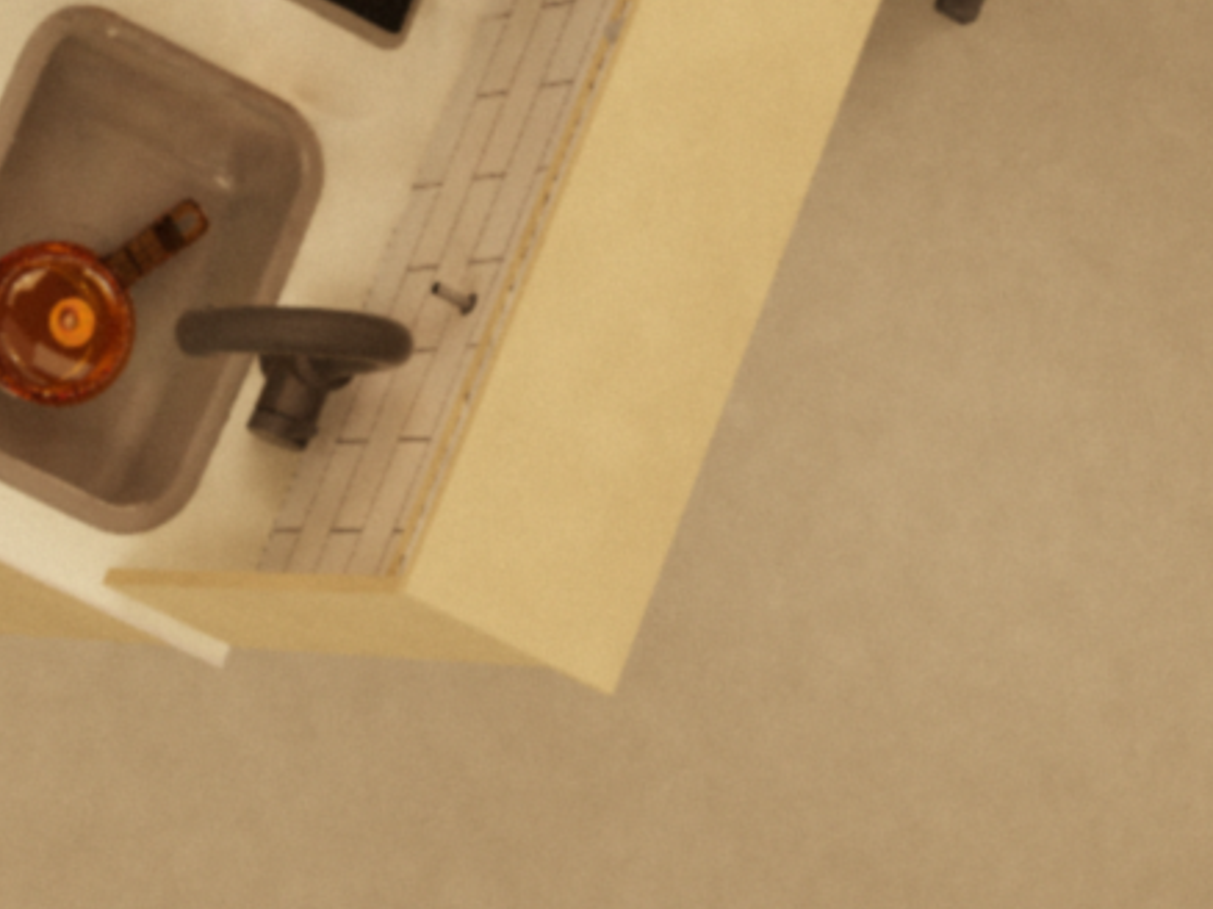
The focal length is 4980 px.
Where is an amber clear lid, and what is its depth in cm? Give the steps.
Position in the image: (67, 361)
Edges: (58, 241), (58, 406)
Size in the image = 406 − 241 = 165 px
Actual size ≈ 8.6 cm
Depth = focal length × actual size / size in the image = 4980 × 8.6 / 165 = 259.6 cm
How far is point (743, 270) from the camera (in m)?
2.220
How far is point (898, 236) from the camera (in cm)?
353.7
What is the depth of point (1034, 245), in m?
3.582
